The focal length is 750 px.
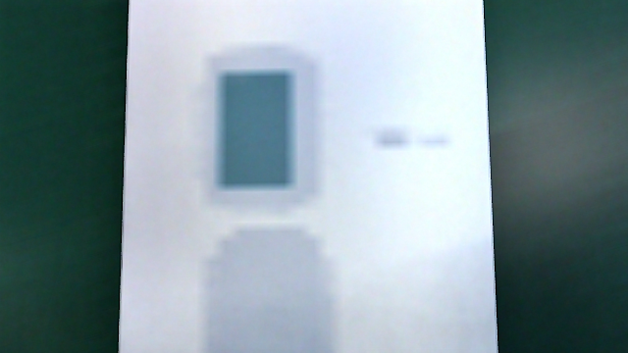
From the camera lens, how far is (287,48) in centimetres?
10.4

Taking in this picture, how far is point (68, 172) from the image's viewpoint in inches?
5.82

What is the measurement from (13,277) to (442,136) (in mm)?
90

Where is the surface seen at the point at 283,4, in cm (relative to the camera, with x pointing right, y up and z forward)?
(-0.4, 2.4, 10.5)

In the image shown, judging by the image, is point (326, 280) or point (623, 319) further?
point (623, 319)

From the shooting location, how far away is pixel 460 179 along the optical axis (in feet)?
0.330

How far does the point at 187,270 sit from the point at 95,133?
6.0 cm

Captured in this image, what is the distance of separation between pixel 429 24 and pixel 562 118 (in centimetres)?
5.6

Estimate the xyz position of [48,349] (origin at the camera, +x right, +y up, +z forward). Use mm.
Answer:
(-50, -33, 143)

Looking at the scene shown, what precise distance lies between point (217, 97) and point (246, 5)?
0.045 feet

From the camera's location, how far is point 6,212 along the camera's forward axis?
0.482 feet

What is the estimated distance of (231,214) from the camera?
0.100m

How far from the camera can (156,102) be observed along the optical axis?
10.3 centimetres

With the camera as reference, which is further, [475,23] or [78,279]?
[78,279]

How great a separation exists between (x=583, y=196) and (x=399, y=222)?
0.061 metres

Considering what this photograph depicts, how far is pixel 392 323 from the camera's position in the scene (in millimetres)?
98

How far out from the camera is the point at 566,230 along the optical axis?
144mm

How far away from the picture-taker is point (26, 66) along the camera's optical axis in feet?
0.496

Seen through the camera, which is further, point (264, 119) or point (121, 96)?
point (121, 96)

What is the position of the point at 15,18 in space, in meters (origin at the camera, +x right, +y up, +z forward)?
(-0.061, 0.032, 0.153)
